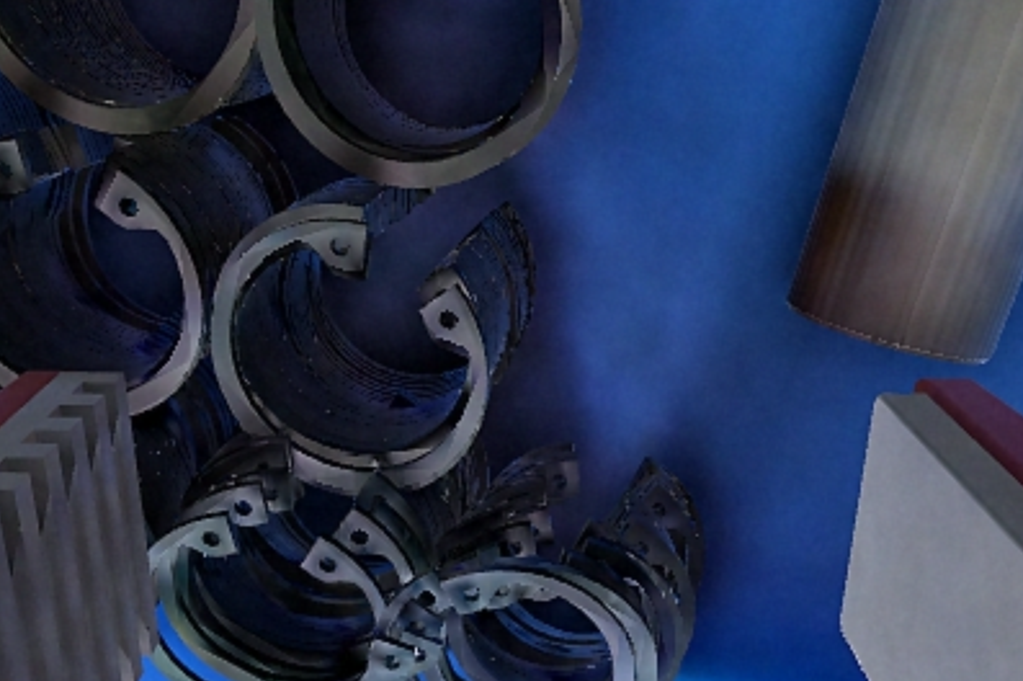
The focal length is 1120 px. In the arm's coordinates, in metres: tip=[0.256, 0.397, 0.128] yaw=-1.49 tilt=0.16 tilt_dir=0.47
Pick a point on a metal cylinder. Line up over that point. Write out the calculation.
Metal cylinder: at (946, 91)
Going straight down, the gripper lands at: (535, 327)
Error right in the image ≈ 0.050 m
Error up in the image ≈ 0.033 m
Image right, in the arm's axes = (cos(yaw), sin(yaw)) = (cos(-1.49), sin(-1.49)) = (0.081, -0.997)
Image up, in the arm's axes = (-sin(yaw), cos(yaw)) = (0.997, 0.081)
Move = error right · image right + error up · image up = 0.050 · (0.081, -0.997) + 0.033 · (0.997, 0.081) = (0.037, -0.047) m
Target = tip + move = (0.256, 0.397) + (0.037, -0.047) = (0.293, 0.350) m
Distance to move = √(0.037² + (-0.047)²) = 0.060 m
Lined up to begin with (within 0.02 m)? 0.060 ≥ 0.02, so no
